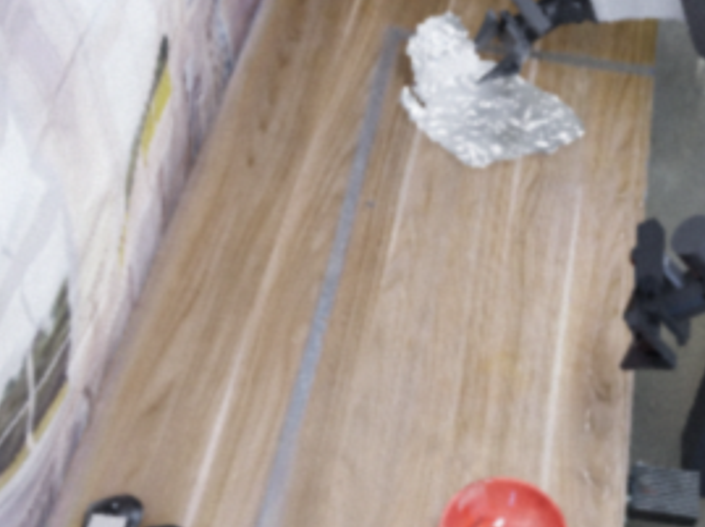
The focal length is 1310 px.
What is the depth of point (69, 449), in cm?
174.1
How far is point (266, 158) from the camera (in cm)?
213.4
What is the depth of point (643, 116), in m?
2.30
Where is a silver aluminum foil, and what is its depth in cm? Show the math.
Location: (517, 124)
Endpoints: (409, 49), (535, 151)
Size in pixels = √((535 - 409)² + (151 - 49)²) = 162 px
Physical size ≈ 27.7 cm
Distance = focal length · physical size / size in pixels = 1310 · 27.7 / 162 = 224.0 cm
